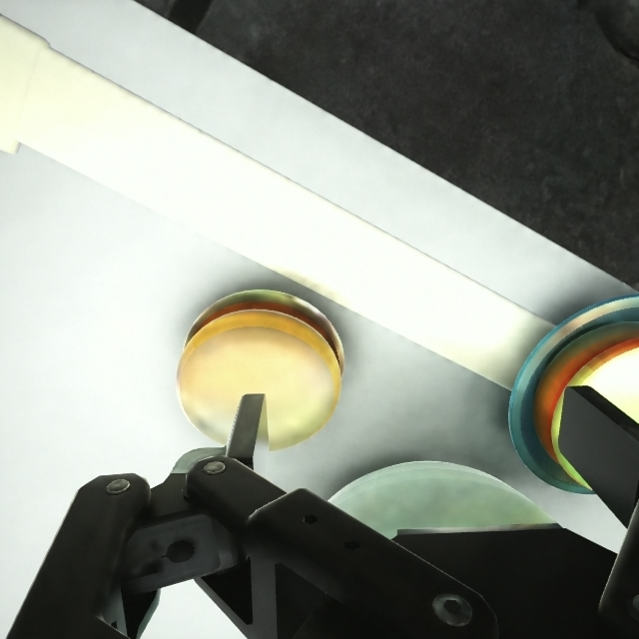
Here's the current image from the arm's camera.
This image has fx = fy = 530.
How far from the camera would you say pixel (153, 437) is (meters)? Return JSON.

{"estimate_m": 0.253}

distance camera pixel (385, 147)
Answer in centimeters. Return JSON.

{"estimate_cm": 20.5}

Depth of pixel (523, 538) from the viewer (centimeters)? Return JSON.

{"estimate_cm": 9.2}

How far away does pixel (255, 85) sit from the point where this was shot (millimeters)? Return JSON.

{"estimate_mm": 195}

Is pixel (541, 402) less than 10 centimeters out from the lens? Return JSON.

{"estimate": false}

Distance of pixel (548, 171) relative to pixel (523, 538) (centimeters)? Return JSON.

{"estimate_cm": 102.1}

